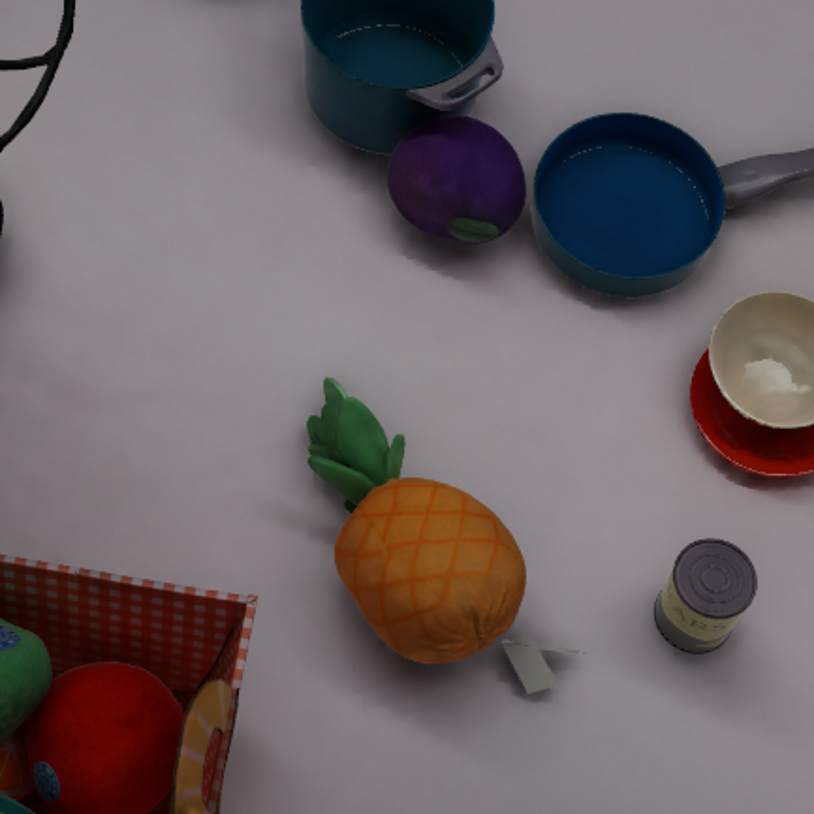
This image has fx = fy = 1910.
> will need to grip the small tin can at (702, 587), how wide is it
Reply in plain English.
Looks like 4.4 cm.
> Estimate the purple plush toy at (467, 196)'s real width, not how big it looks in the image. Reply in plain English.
Maybe 8.1 cm.
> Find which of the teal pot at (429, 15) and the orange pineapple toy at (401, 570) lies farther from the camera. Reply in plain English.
The teal pot is deeper.
